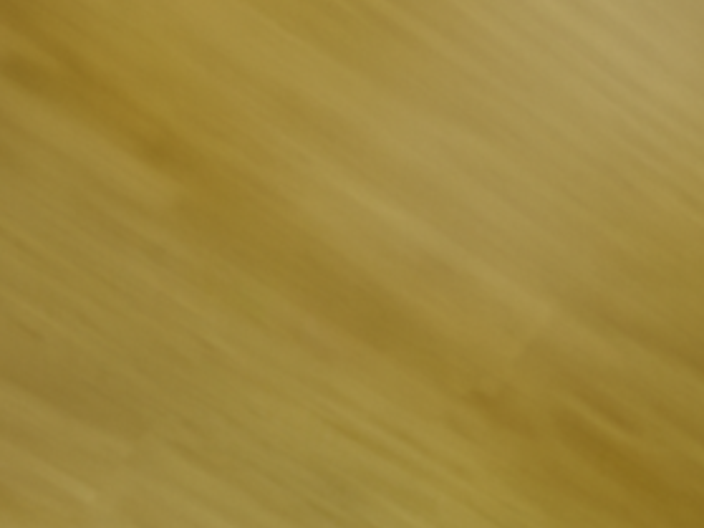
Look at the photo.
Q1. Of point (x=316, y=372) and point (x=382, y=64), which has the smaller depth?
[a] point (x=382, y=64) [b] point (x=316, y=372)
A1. a

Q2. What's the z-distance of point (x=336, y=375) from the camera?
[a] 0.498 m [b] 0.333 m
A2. b

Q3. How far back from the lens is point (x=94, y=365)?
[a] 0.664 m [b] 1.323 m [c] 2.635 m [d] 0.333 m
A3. d

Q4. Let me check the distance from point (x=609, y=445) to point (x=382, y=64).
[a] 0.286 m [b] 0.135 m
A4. b

